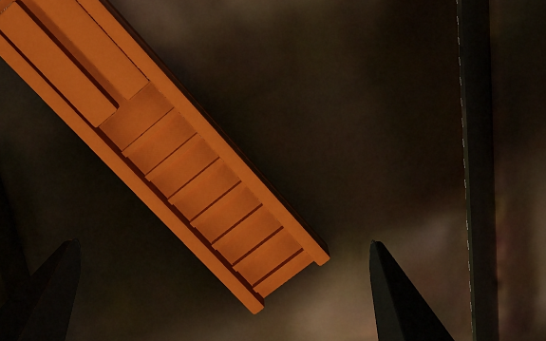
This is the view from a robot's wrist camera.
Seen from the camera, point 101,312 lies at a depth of 132 millimeters.
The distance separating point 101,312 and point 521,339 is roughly 86 millimeters.
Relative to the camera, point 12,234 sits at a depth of 136 millimeters.
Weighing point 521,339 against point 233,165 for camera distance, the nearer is point 233,165.
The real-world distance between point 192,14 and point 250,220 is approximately 38 millimeters.
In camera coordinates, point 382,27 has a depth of 114 millimeters.
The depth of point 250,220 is 121 millimeters.
